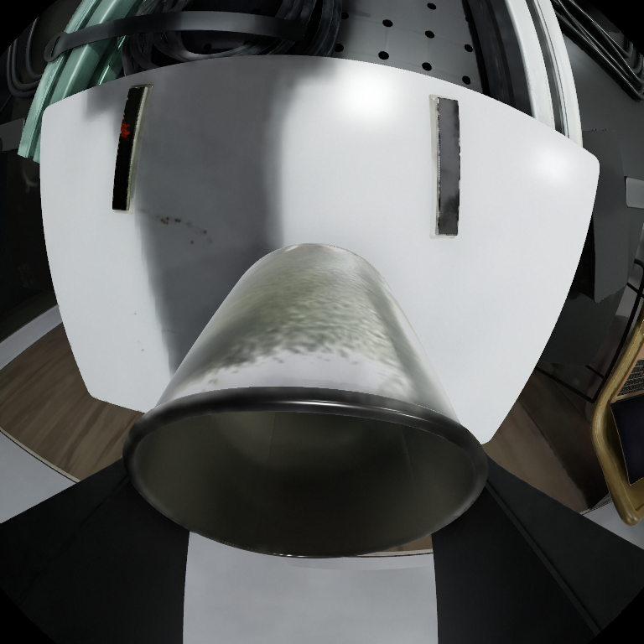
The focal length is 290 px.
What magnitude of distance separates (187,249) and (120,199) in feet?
0.138

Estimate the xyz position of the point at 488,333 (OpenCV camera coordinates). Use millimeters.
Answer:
(86, 6, 131)

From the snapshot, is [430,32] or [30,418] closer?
[430,32]

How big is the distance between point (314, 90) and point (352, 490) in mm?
137

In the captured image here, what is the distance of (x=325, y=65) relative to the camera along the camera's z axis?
0.078 meters

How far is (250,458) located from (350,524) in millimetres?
36

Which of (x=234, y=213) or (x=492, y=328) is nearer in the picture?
(x=234, y=213)

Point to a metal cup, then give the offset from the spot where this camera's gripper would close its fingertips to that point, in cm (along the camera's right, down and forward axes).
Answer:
(279, 457), offset (-1.1, 1.4, 1.3)

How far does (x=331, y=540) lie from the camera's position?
0.062m

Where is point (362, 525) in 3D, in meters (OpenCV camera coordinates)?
(0.011, 0.055, 0.063)

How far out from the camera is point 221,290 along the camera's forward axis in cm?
12.4

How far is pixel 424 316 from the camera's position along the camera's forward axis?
128 mm

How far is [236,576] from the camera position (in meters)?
0.267

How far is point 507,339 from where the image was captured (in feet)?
0.436

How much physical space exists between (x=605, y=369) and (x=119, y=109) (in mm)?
1330

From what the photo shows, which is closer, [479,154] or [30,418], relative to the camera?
[479,154]

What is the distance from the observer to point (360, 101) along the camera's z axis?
8.5 centimetres

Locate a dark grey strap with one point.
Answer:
[204, 22]

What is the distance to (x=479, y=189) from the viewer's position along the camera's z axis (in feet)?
0.325
